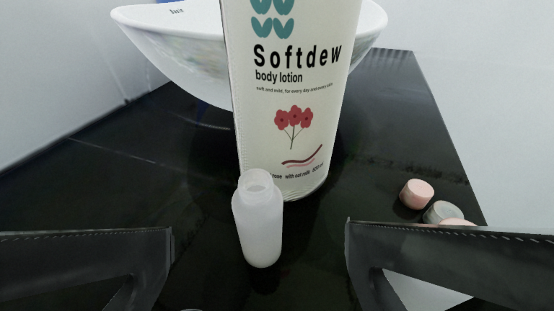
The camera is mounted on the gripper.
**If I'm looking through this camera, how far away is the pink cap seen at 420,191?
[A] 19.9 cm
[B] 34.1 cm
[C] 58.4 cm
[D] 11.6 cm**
A

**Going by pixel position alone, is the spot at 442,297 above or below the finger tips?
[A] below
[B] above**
A

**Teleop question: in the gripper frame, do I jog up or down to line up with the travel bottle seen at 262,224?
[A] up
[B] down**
B

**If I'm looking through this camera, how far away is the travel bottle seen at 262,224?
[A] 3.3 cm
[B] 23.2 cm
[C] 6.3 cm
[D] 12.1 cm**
D

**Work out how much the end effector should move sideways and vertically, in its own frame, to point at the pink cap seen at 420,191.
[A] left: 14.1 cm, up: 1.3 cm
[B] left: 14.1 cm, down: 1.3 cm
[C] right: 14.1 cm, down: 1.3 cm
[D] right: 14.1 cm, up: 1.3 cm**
C

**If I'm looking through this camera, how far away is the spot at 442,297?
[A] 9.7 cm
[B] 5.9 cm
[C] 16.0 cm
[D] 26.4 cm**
A

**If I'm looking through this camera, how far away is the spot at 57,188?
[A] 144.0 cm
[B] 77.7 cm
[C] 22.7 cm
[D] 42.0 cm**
C

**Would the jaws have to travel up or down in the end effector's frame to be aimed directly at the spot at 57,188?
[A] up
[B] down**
B

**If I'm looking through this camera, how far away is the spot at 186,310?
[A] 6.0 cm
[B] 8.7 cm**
B

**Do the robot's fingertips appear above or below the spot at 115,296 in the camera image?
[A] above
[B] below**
A

